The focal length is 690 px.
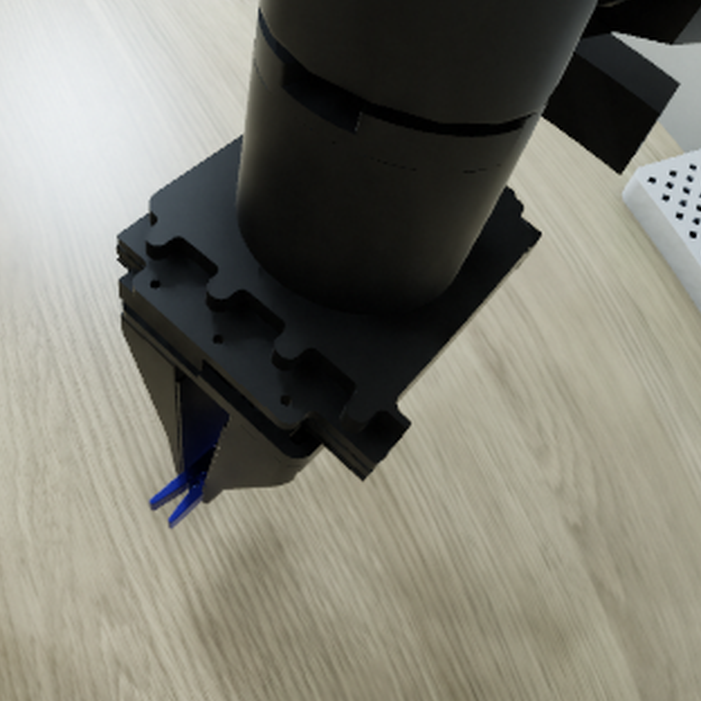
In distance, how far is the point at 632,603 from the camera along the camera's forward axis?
25.9 cm

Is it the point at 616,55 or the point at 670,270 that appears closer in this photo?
the point at 616,55

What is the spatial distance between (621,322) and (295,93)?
25.4cm

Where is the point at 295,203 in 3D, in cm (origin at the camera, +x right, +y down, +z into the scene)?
(-1.0, -2.8, 13.0)

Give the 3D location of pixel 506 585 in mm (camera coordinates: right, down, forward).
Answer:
(63, 88, 254)

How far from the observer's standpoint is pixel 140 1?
380 mm

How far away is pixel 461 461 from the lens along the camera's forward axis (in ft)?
0.90

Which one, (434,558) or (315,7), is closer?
(315,7)

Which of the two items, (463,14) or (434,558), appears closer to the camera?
(463,14)

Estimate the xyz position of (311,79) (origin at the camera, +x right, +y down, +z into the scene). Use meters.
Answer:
(-0.005, -0.047, 0.116)

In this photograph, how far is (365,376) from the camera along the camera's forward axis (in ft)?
0.48

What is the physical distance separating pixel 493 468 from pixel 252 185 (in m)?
0.18

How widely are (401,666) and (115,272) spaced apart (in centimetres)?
19.8

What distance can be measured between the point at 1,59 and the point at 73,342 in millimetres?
203

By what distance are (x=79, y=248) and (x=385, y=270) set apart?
7.78 inches

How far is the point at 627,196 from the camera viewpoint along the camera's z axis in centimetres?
35.7

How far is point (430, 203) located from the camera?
122mm

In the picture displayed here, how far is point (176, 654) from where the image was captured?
0.22m

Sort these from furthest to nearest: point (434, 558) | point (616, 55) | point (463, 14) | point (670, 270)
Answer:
1. point (670, 270)
2. point (434, 558)
3. point (616, 55)
4. point (463, 14)

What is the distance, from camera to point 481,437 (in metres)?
0.28

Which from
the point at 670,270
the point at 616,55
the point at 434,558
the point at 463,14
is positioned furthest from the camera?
the point at 670,270

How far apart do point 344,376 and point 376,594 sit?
0.13 meters

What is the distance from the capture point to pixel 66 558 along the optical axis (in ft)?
0.74
